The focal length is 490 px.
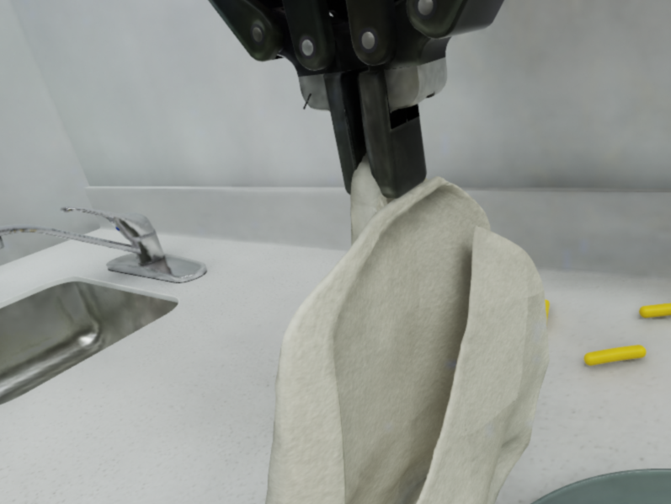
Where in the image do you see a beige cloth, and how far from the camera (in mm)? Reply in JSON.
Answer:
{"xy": [443, 351], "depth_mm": 200}

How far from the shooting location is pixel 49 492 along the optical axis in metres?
0.420

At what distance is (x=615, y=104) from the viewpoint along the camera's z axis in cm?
48.3

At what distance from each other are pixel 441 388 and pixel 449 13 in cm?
14.9

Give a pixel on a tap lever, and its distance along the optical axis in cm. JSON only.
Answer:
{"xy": [135, 222], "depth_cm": 84.5}

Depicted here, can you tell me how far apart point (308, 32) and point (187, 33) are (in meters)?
0.789

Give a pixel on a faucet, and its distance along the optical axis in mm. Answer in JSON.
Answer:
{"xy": [159, 268], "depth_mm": 846}

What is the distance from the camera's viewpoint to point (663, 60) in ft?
1.455

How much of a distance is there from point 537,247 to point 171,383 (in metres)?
0.447

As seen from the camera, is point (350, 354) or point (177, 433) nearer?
point (350, 354)

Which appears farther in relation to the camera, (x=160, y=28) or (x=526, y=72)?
(x=160, y=28)

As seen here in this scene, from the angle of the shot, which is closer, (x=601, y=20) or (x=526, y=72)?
(x=601, y=20)

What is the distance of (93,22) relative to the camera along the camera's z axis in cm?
98.4

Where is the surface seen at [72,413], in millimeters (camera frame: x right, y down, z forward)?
(-259, 164, 524)

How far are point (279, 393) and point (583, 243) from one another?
1.731 ft

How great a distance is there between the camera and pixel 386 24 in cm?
12.6

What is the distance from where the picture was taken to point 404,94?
136 millimetres

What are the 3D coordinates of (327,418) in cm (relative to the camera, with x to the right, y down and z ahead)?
(-0.1, 4.2, 12.3)

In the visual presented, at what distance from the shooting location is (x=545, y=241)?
573 millimetres

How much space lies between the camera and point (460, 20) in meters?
0.115
